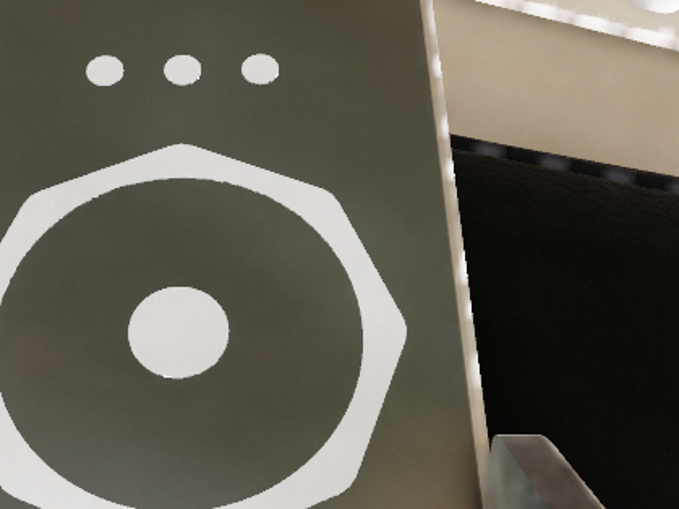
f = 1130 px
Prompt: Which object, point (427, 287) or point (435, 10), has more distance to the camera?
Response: point (435, 10)

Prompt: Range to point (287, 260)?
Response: 14.6 cm

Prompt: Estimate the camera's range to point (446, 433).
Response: 13.6 cm

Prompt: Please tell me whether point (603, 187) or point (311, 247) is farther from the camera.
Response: point (603, 187)

